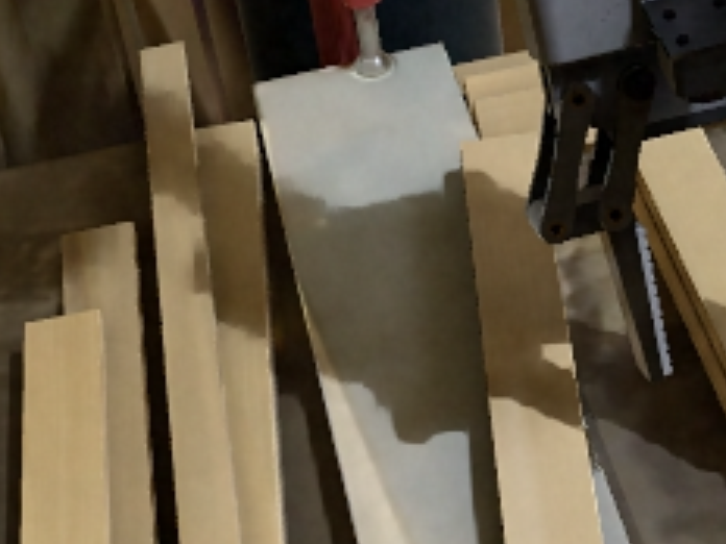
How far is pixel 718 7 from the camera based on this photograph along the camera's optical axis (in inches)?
24.00

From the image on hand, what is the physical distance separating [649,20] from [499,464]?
6.70 inches

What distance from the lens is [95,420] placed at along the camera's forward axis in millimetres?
762

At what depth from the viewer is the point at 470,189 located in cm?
81.3

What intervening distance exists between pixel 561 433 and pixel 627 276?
0.07 metres

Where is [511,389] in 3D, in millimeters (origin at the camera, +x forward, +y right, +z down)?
(715, 56, 44)

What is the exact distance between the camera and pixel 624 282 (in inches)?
25.75

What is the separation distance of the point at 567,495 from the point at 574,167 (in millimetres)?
117

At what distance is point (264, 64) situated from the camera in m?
1.13

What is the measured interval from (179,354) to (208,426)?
0.05 meters

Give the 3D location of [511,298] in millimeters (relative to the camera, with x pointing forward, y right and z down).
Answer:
(755, 58, 11)

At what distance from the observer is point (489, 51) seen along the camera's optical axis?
1138 millimetres

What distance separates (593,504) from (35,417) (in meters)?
0.24

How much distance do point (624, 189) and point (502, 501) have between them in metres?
0.12

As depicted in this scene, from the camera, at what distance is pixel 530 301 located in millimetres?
752

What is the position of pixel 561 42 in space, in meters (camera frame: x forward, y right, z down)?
(0.626, 0.064, -0.074)

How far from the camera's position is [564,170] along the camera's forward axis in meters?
0.64

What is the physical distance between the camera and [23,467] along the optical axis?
0.75 m
